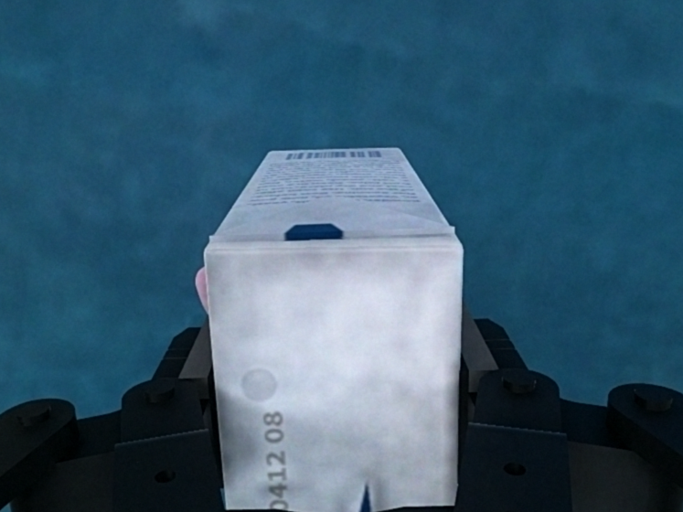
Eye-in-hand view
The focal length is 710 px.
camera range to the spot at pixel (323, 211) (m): 0.124
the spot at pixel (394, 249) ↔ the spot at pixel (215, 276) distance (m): 0.029
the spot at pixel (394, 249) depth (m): 0.112
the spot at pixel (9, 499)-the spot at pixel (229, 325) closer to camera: spot at pixel (9, 499)
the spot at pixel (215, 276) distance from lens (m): 0.113
